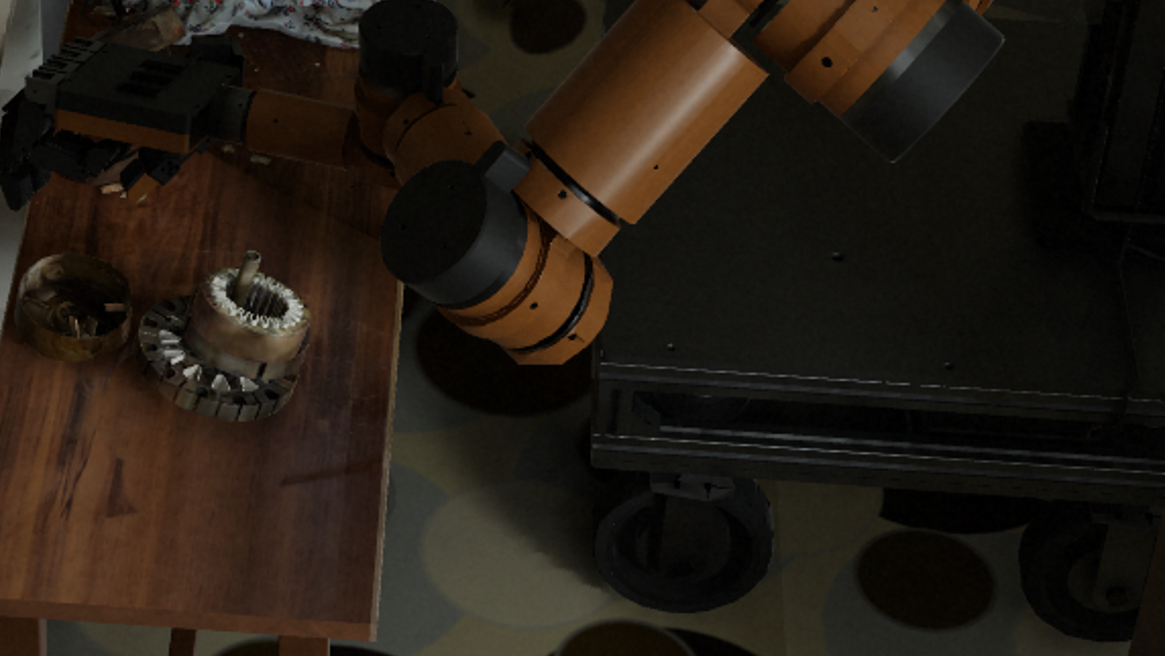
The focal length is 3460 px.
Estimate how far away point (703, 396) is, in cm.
310.0
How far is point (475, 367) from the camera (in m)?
3.56
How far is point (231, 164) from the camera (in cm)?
308.6
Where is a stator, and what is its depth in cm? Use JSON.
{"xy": [273, 304], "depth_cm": 282.5}
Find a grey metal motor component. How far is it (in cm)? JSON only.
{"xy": [184, 373], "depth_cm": 279.8}
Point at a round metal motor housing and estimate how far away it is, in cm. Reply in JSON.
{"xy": [35, 320], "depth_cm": 288.6}
